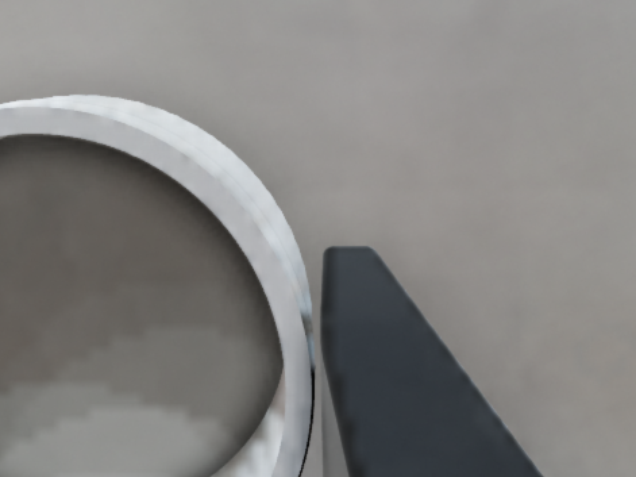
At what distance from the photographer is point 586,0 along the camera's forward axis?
0.135 metres

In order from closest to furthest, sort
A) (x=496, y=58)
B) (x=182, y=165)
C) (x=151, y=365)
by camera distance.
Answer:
(x=182, y=165) < (x=151, y=365) < (x=496, y=58)

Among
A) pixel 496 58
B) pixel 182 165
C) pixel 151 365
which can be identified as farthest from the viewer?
pixel 496 58

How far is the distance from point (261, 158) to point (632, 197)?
0.046 meters

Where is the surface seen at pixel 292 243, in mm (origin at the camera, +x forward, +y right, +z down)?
(90, -2, 0)

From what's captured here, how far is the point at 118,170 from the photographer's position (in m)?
0.094

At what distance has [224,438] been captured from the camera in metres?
0.099

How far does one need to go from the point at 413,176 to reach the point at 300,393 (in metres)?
0.064

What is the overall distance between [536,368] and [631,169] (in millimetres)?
28

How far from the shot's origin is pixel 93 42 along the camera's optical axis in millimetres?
137

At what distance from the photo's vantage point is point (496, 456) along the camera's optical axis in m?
0.062

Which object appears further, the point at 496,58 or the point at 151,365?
the point at 496,58

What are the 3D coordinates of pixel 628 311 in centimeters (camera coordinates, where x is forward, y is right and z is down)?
(14.3, 3.9, 0.9)

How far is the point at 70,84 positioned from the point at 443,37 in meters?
0.046

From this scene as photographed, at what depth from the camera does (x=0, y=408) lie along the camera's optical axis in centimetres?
9.8

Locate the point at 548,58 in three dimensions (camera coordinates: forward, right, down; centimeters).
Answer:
(13.7, 2.8, -2.2)

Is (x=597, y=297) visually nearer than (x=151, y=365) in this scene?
No

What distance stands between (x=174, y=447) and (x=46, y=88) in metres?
0.057

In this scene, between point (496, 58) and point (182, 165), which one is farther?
point (496, 58)

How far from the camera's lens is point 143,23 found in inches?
5.38

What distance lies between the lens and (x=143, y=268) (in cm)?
9.6

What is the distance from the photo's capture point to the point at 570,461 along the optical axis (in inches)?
5.79
